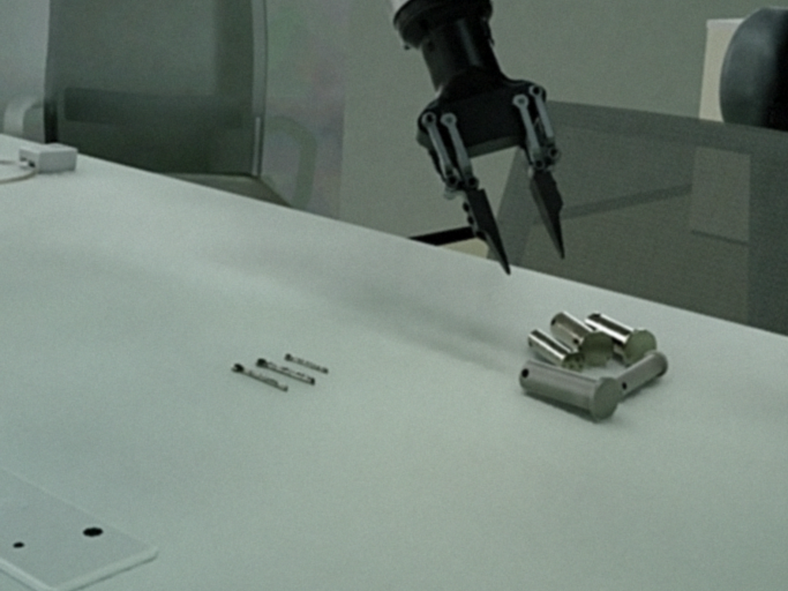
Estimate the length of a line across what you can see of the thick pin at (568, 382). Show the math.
Actual size ≈ 6.8 cm
Edges: (523, 364), (618, 403)
Size in pixels = √((618 - 523)² + (403 - 364)²) = 103 px
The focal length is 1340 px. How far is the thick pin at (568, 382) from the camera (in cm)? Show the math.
Depth = focal length × actual size / size in pixels = 1340 × 6.8 / 103 = 88.5 cm
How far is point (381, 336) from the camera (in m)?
0.956
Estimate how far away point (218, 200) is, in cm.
136.7
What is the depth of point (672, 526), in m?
0.678
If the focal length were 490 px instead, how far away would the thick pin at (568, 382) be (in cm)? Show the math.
Depth = focal length × actual size / size in pixels = 490 × 6.8 / 103 = 32.3 cm
